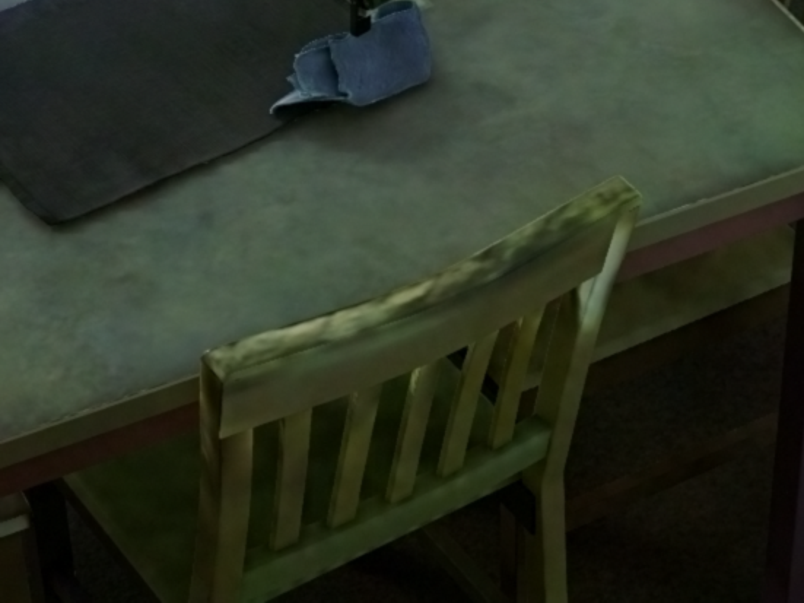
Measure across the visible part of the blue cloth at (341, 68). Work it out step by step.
Physical size ≈ 14.6 cm
Endpoints: (294, 87), (427, 34)
Apparent size = √((427 − 294)² + (87 − 34)²) = 143 px
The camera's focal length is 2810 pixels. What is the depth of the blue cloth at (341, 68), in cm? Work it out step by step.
Depth = focal length × physical size ÷ apparent size = 2810 × 14.6 ÷ 143 = 286.9 cm
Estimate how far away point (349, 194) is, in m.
2.67
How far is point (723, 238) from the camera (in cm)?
276.3
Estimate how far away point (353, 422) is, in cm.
248.2
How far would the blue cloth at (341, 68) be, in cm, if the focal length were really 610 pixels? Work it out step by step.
Depth = focal length × physical size ÷ apparent size = 610 × 14.6 ÷ 143 = 62.3 cm
